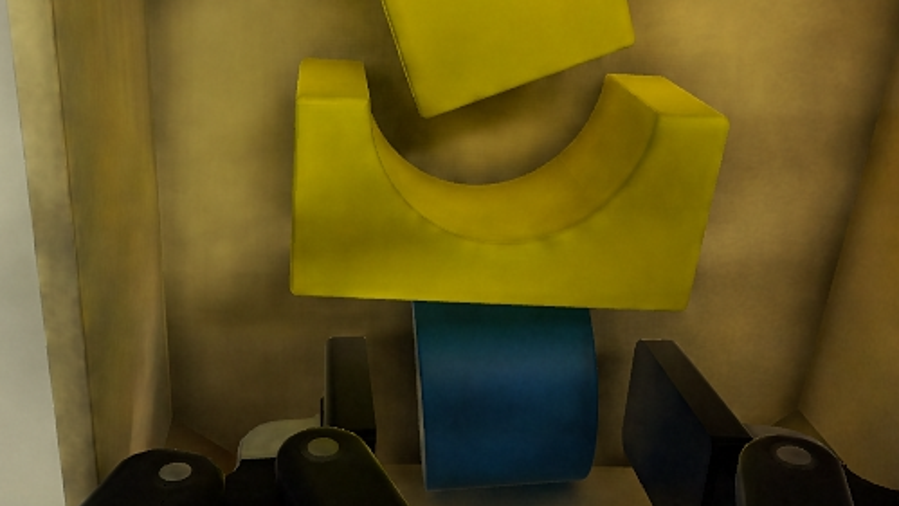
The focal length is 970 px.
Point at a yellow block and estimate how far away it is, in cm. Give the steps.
Pixel: (620, 211)
Edge pixels: (294, 176), (713, 197)
Span in the image = √((713 - 294)² + (197 - 176)²) = 420 px
True span ≈ 6.0 cm
Depth = focal length · true span / span in the image = 970 · 6.0 / 420 = 13.9 cm
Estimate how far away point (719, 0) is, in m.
0.155
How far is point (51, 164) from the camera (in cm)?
10.6
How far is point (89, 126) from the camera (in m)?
0.116
